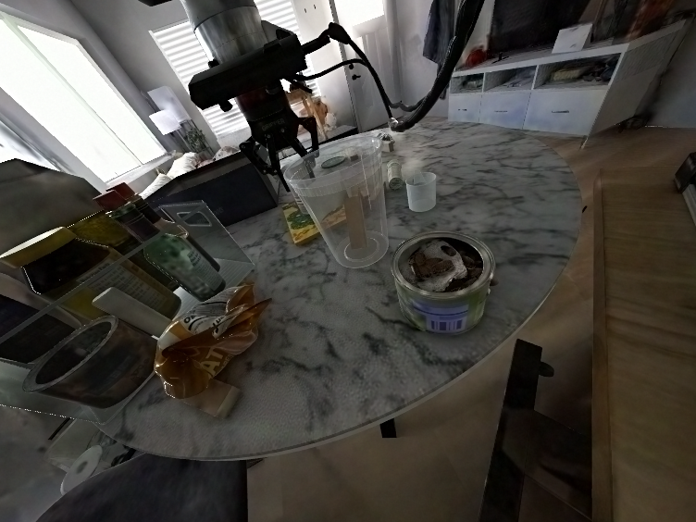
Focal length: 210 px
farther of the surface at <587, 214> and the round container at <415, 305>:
The surface at <587, 214>.
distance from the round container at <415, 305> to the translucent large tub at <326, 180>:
0.141 m.
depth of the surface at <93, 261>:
0.248 m.
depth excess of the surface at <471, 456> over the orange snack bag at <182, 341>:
0.461 m.
